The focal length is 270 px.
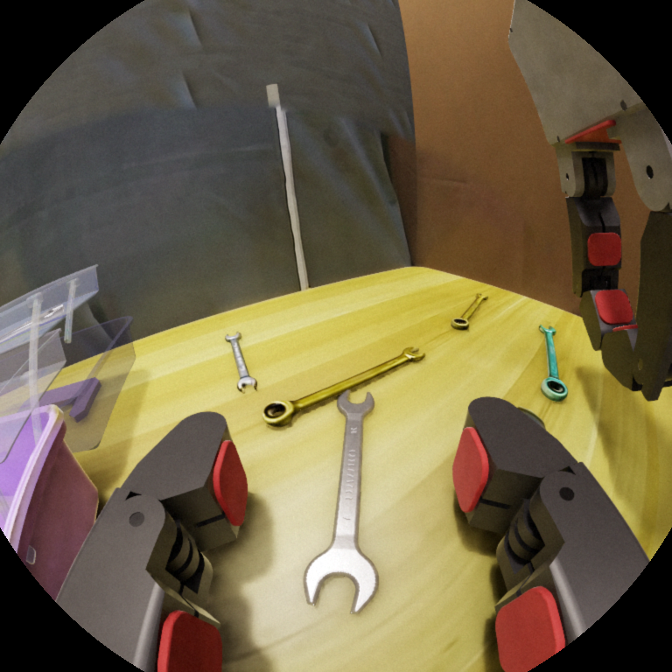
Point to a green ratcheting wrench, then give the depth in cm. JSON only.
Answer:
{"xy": [549, 391], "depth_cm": 17.1}

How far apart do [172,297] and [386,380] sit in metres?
0.32

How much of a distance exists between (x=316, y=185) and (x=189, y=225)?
0.22 metres

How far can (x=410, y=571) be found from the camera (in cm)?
8.4

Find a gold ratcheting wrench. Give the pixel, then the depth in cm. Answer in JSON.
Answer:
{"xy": [290, 408], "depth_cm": 18.2}

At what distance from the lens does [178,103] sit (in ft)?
0.73

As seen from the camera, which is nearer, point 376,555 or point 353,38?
point 376,555

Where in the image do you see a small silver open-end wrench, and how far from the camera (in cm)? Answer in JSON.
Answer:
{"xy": [235, 346], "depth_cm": 27.5}

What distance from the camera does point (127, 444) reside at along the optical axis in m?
0.15

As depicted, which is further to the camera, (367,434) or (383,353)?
(383,353)

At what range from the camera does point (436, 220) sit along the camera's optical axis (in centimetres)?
53.9

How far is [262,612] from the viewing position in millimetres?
67

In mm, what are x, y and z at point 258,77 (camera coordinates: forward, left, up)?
(265, 122, 407)

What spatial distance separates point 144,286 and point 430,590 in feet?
1.41

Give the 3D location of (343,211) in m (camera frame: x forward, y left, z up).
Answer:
(0.458, -0.014, 0.231)

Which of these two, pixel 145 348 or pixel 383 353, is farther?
pixel 145 348

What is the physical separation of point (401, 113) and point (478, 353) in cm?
55.2

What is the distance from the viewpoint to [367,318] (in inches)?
13.36

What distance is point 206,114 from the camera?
0.26 meters

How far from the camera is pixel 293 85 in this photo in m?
0.30
